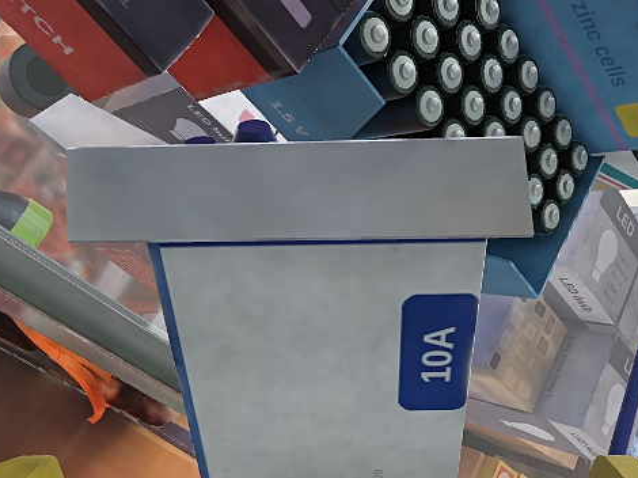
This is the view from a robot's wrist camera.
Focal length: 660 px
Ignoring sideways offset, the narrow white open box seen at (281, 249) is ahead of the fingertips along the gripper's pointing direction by 2.6 cm.
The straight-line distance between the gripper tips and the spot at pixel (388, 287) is 3.4 cm.
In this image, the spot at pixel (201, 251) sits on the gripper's left.
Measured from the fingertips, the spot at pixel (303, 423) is 3.0 cm away.
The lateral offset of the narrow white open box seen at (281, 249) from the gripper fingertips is 0.8 cm to the left.
